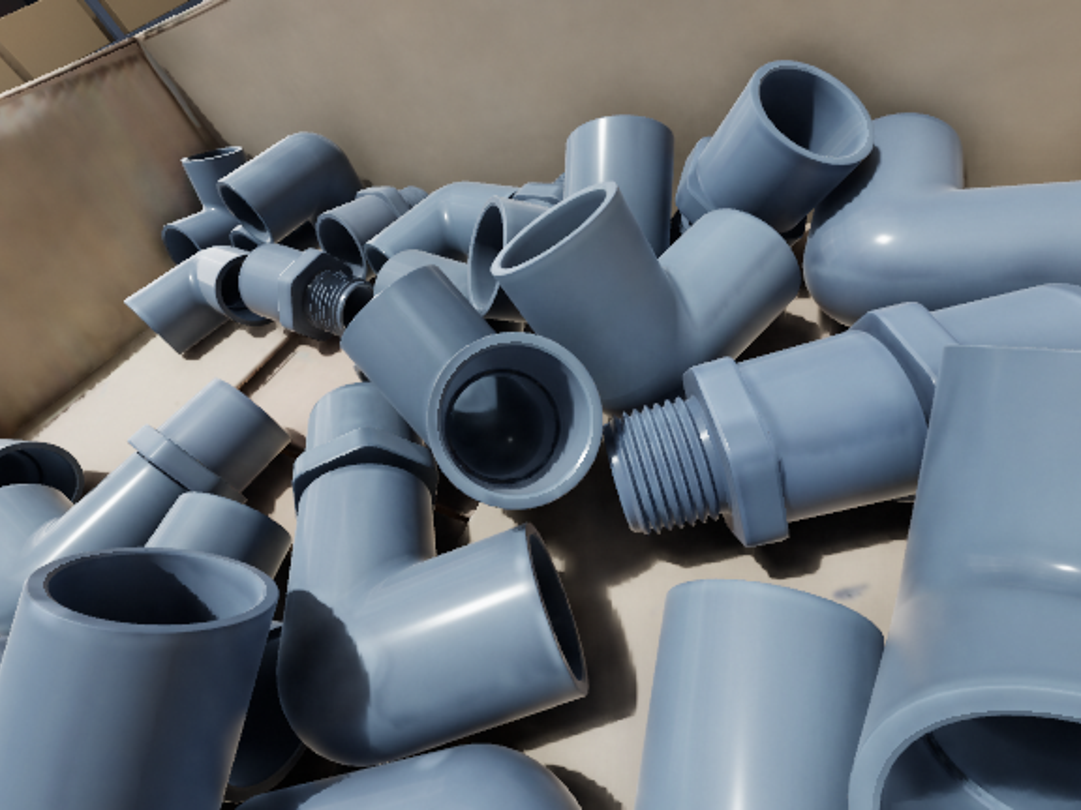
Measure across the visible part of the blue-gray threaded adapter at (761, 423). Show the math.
Actual size ≈ 2.4 cm
Edges: (744, 362), (790, 520)
Size in pixels = sqrt((790 - 744)^2 + (520 - 362)^2) = 165 px
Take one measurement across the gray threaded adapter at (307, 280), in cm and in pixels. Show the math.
Actual size ≈ 2.8 cm
Edges: (284, 327), (322, 251)
Size in pixels = sqrt((322 - 284)^2 + (327 - 251)^2) = 85 px
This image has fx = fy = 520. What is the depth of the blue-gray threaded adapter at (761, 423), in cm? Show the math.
Distance from the camera = focal length * actual size / size in pixels = 520 * 2.4 / 165 = 7.6 cm
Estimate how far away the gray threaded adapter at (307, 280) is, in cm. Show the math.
Distance from the camera = focal length * actual size / size in pixels = 520 * 2.8 / 85 = 17.1 cm
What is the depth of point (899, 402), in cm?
6.8
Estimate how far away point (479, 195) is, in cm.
15.9
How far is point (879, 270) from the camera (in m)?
0.091
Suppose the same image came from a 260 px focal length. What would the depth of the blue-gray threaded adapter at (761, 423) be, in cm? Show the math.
Distance from the camera = focal length * actual size / size in pixels = 260 * 2.4 / 165 = 3.8 cm
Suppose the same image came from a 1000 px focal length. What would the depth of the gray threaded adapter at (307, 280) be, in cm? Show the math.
Distance from the camera = focal length * actual size / size in pixels = 1000 * 2.8 / 85 = 32.9 cm
